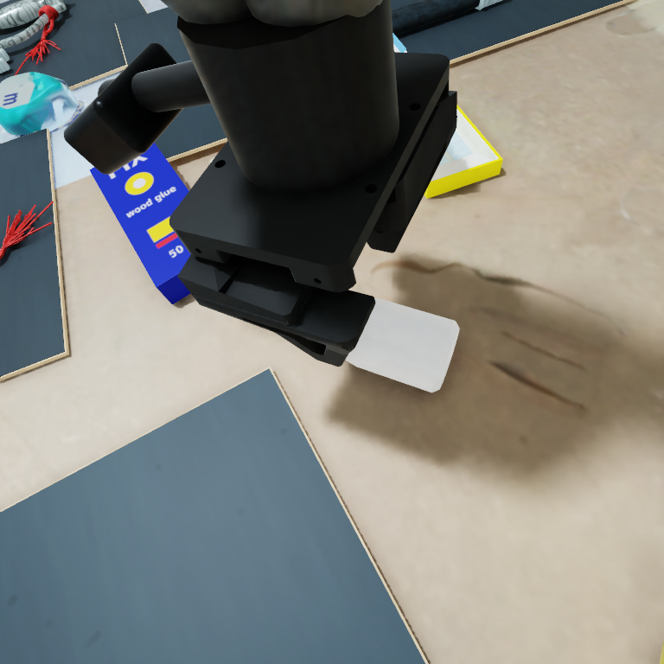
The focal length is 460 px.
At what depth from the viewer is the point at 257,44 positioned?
10.7 centimetres

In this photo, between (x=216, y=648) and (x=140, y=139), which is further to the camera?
(x=216, y=648)

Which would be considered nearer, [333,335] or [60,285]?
[333,335]

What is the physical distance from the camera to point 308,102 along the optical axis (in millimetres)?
118

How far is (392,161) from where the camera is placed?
0.472ft

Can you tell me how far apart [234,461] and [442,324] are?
129 millimetres

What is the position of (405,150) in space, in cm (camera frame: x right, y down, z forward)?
(2.4, -5.8, 14.7)

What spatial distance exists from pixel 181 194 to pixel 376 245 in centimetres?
15.0

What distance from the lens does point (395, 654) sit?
0.191 meters

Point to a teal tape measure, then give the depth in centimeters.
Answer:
(21, 108), 40.4 centimeters

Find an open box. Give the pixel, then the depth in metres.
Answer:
(488, 166), 0.318 metres

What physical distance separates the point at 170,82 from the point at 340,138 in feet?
0.235

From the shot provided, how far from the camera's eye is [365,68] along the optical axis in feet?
0.390

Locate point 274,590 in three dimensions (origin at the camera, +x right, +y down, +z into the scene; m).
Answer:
(-0.026, 0.118, 0.208)

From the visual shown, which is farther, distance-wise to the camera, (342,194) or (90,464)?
(90,464)

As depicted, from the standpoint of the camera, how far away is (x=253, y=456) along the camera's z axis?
241mm

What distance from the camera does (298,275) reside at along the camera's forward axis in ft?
0.455

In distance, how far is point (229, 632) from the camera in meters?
0.202

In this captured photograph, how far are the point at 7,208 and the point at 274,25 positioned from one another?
35.9cm
